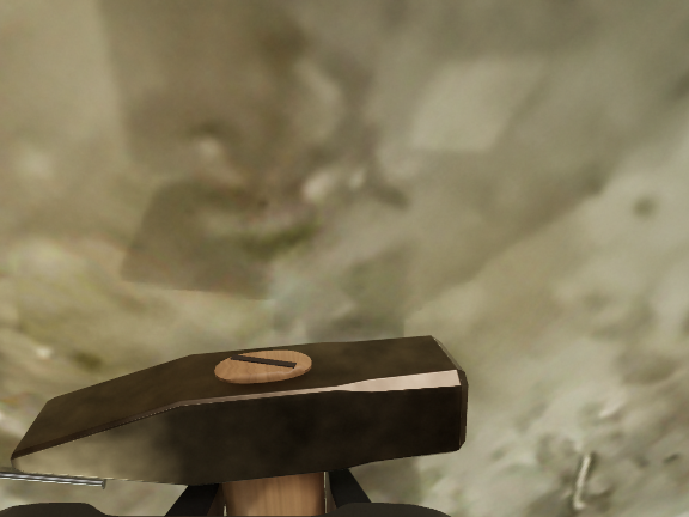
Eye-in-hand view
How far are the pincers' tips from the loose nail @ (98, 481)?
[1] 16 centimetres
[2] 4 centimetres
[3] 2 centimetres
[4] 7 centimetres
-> [4]
